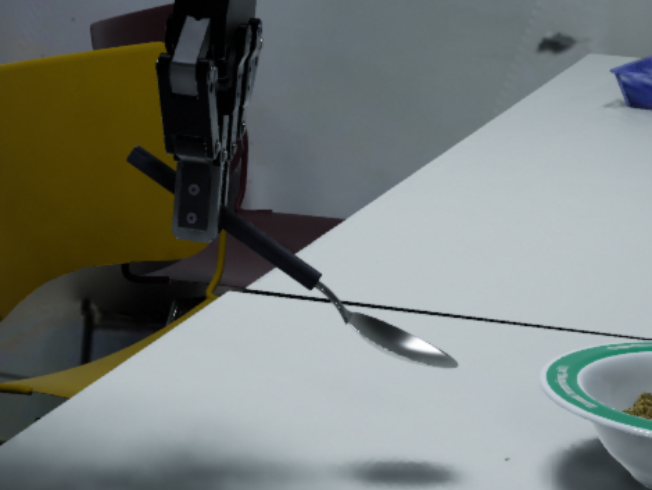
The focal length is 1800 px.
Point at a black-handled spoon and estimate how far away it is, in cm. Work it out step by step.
Location: (244, 233)
Edges: (219, 222), (436, 367)
Apparent size = √((436 − 219)² + (367 − 222)²) = 261 px
Real size ≈ 12.9 cm
Depth = focal length × real size ÷ apparent size = 1800 × 12.9 ÷ 261 = 89.0 cm
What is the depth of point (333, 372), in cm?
105.1
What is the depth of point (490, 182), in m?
1.626
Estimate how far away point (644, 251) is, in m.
1.389
